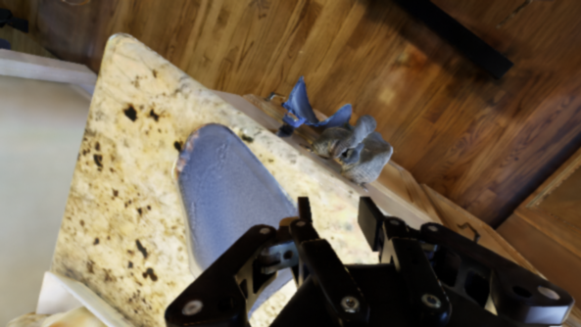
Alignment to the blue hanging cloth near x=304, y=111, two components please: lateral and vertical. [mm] 2 mm left, 50 mm up
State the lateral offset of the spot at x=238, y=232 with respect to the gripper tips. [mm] 95 mm left
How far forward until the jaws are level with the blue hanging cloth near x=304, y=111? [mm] about 368 mm
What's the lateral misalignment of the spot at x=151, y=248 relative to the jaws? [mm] 230 mm left
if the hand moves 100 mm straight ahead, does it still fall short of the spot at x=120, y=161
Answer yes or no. yes
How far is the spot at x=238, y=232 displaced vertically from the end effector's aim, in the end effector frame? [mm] 75 mm down
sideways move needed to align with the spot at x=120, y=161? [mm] 256 mm left
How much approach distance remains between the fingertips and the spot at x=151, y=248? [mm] about 146 mm
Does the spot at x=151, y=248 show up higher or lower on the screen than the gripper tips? lower
